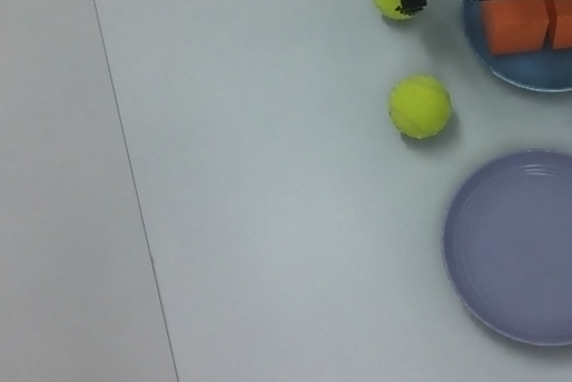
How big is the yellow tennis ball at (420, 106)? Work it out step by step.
Real span ≈ 6.8 cm
Opposite edges: (420, 74), (420, 138)
Span in pixels = 138 - 74 = 64 px
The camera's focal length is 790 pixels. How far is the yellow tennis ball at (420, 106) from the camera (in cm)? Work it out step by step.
Depth = focal length · real span / span in pixels = 790 · 6.8 / 64 = 83.9 cm
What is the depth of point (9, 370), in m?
0.80
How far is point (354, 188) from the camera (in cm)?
85.4
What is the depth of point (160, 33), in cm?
97.5
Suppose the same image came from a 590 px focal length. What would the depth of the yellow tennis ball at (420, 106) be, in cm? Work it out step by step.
Depth = focal length · real span / span in pixels = 590 · 6.8 / 64 = 62.7 cm
